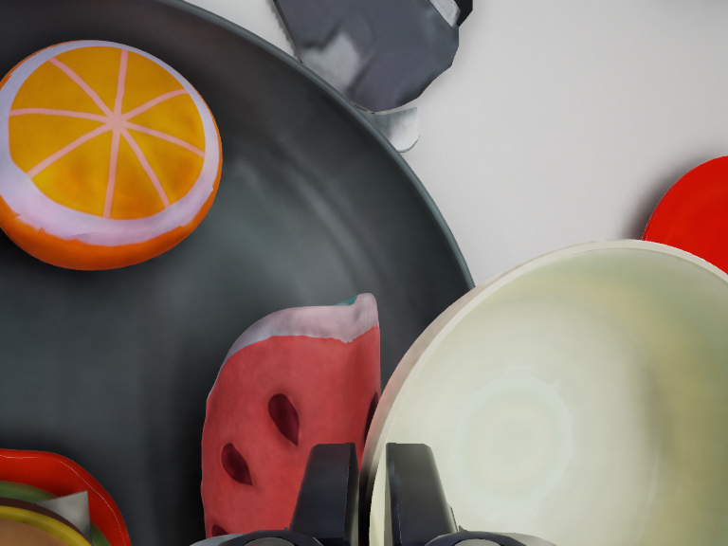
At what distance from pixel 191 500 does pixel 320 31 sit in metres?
0.147

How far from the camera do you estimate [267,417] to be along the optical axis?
0.172 meters

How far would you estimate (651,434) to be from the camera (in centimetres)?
14.4

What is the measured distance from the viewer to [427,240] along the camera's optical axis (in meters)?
0.208

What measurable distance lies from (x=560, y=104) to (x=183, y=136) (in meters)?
0.147

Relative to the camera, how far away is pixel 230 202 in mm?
211

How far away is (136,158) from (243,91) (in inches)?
1.83

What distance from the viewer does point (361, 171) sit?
20.6 cm

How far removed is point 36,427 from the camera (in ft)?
0.643

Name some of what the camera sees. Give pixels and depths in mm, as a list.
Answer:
- orange plush fruit (88, 123): 158 mm

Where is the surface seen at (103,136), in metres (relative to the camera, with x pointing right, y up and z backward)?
(-0.058, 0.030, -0.158)

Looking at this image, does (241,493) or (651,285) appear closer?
(651,285)

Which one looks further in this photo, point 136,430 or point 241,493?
point 136,430

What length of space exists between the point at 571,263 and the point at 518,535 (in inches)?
2.00

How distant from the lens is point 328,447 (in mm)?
104

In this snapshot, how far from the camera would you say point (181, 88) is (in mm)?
175

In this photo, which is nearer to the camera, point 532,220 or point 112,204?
point 112,204

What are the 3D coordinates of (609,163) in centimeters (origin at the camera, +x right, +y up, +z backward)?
(9.2, 4.1, -26.7)
